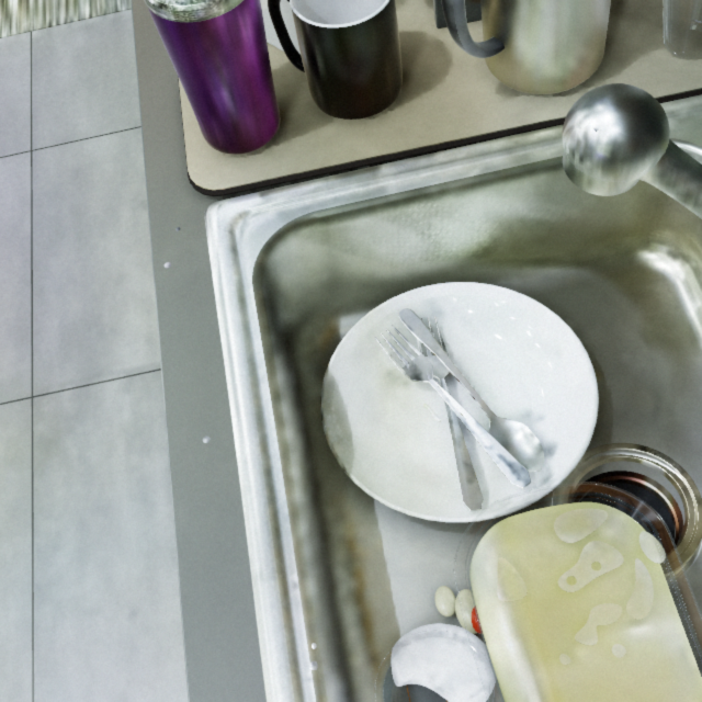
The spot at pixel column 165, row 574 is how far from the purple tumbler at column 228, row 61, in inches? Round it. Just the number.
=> 40
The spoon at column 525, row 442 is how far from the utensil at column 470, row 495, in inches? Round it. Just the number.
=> 3
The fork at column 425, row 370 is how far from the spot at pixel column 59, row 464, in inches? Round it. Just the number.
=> 41
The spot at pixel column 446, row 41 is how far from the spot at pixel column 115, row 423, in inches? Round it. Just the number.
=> 42
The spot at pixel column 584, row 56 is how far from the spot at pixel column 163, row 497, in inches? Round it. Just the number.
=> 43
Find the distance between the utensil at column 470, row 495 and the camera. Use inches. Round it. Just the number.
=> 31
